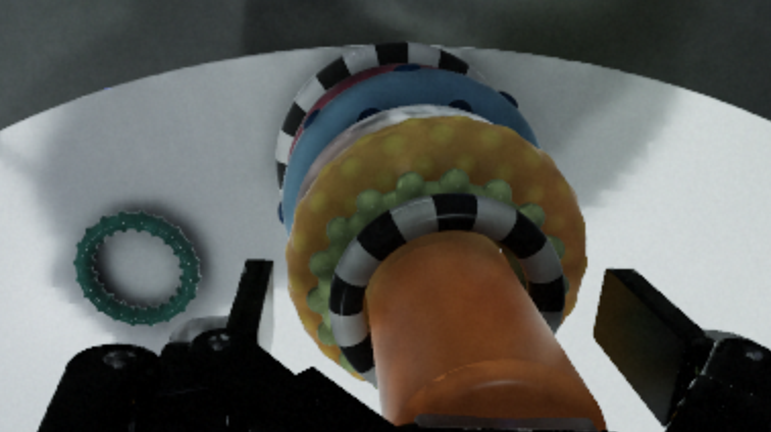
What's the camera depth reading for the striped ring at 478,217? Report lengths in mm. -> 139mm.
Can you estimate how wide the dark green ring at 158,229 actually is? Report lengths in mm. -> 60mm.
